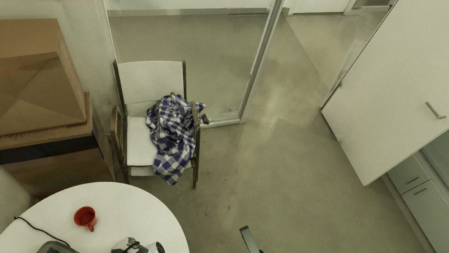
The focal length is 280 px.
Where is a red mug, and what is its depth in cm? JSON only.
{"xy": [85, 218], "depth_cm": 135.3}
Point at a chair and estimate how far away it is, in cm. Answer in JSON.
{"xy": [162, 78], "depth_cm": 187.3}
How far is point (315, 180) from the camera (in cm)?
252.6
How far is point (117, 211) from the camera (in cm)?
139.8
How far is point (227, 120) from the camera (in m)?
2.725
